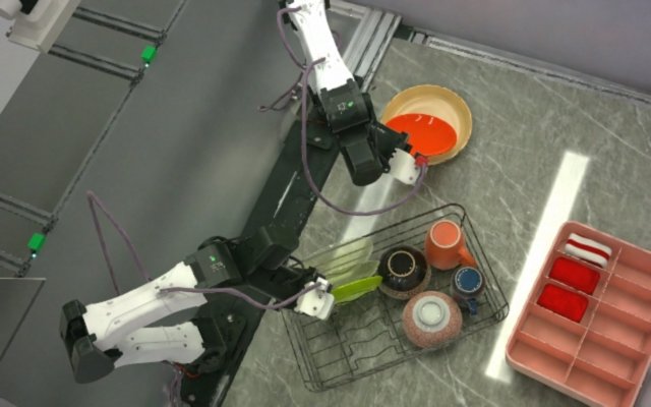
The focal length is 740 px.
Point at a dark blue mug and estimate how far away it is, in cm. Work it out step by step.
Location: (466, 287)
Edges: (450, 287), (484, 293)
Size in pixels = √((484 - 450)² + (293 - 287)²) = 35 px
Real size ≈ 6.3 cm
Depth = focal length × real size / size in pixels = 740 × 6.3 / 35 = 133.2 cm
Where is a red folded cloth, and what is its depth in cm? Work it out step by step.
Location: (570, 306)
Edges: (541, 291), (584, 311)
Size in pixels = √((584 - 541)² + (311 - 291)²) = 47 px
Real size ≈ 8.6 cm
Depth = focal length × real size / size in pixels = 740 × 8.6 / 47 = 135.4 cm
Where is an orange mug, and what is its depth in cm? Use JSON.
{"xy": [444, 239], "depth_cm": 140.9}
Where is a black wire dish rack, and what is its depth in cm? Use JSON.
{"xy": [359, 376], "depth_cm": 137.8}
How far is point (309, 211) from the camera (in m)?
1.613
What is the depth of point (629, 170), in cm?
154.3
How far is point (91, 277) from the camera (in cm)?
162.9
